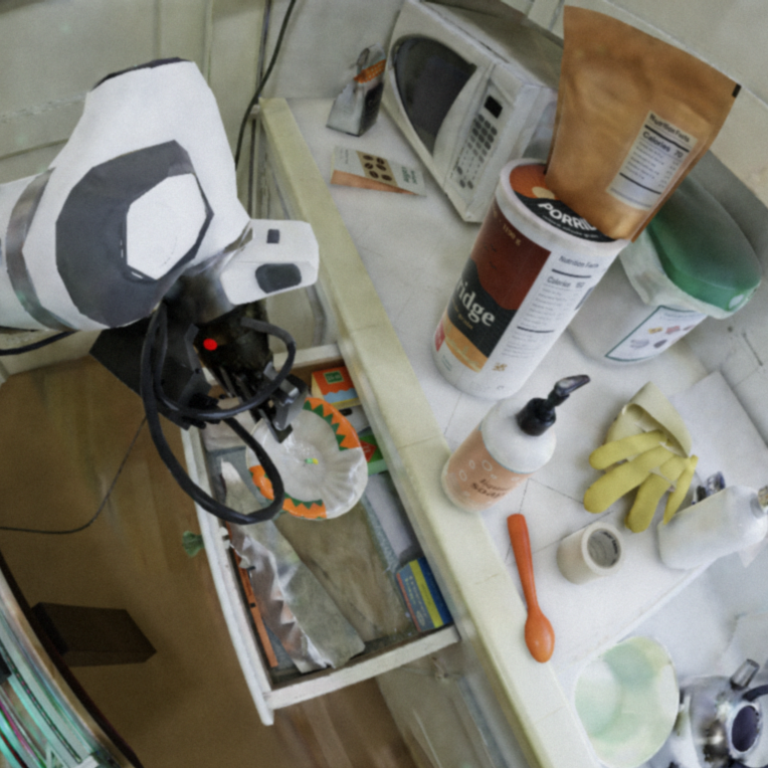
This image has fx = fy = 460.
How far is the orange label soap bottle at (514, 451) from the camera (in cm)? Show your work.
Actual size ≈ 6.4 cm
Edges: (479, 422), (537, 470)
Apparent size = √((537 - 479)² + (470 - 422)²) = 75 px
Depth = focal length × actual size / apparent size = 460 × 6.4 / 75 = 39.3 cm
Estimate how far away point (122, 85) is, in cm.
17.9
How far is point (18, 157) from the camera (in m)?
0.71
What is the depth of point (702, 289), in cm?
44.3
